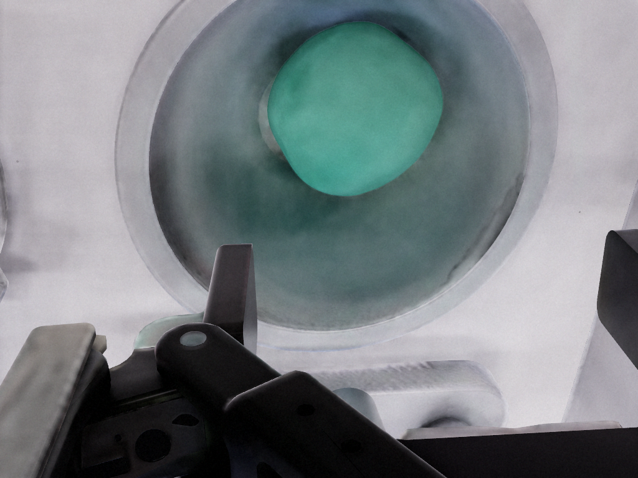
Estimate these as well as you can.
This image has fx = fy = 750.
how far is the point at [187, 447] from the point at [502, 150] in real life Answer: My estimate is 8.7 inches.
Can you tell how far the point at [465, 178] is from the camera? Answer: Around 12.7 inches.
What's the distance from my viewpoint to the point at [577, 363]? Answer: I'd say 13.6 inches.
